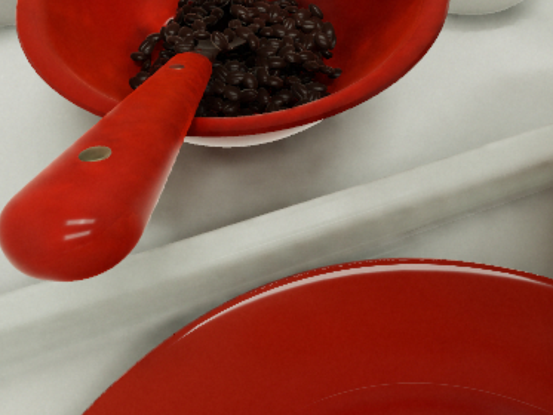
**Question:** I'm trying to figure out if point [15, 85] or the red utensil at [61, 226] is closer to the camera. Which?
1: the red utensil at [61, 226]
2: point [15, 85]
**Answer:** 1

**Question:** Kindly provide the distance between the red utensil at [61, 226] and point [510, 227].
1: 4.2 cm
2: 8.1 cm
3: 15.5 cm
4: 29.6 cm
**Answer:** 3

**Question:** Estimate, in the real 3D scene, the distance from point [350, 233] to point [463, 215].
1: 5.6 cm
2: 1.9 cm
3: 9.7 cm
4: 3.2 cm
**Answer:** 1

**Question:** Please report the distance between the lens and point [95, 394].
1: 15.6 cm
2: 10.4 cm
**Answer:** 2

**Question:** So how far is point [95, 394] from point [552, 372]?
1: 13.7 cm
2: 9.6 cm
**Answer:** 1

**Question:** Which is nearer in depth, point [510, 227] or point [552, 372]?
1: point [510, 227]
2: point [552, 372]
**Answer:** 2

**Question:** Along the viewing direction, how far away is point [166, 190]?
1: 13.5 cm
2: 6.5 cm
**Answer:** 1

